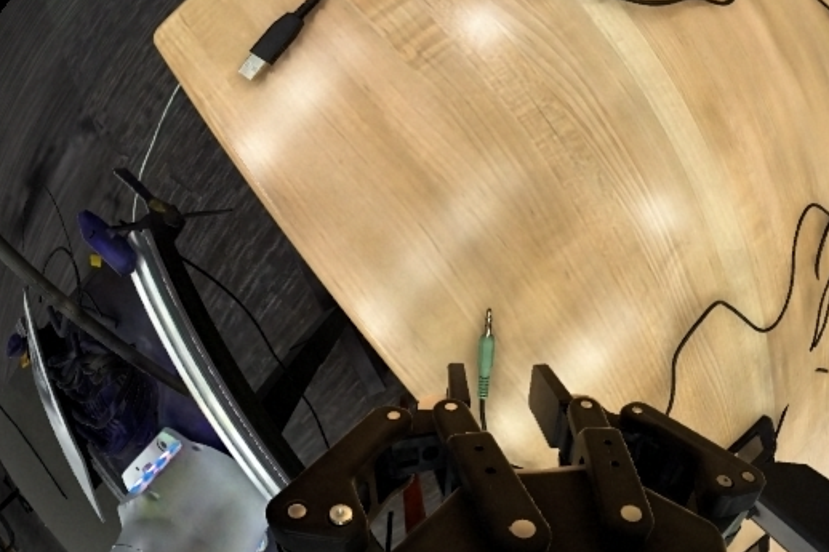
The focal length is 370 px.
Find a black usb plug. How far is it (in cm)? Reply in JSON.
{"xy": [292, 28], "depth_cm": 13.5}
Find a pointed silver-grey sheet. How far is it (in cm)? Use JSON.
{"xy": [42, 378], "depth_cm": 26.0}
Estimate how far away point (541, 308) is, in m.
0.19
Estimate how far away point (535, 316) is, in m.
0.20
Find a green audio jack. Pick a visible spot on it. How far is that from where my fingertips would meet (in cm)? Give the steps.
Where the fingertips would meet: pixel (496, 381), depth ~ 16.6 cm
Green audio jack: pixel (484, 381), depth ~ 20.0 cm
Forward = object depth - fingertip depth = 20.0 - 16.6 = 3.4 cm
Right of the fingertips ~ -0.1 cm
Down from the fingertips ~ 0.5 cm
Straight-line distance = sqrt(forward**2 + right**2 + down**2) = sqrt(3.4**2 + (-0.1)**2 + 0.5**2) = 3.4 cm
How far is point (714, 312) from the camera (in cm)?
19.5
